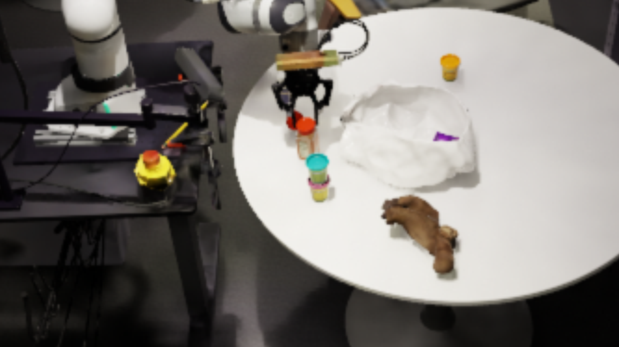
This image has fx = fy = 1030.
> the depth at the white bag @ (391,149)?
2.30 m
> Along the viewing direction, how far away is the brown toy animal @ (426,227)?
2.16 m
> Quick one: depth of the surface at (45,192)?
2.26 m
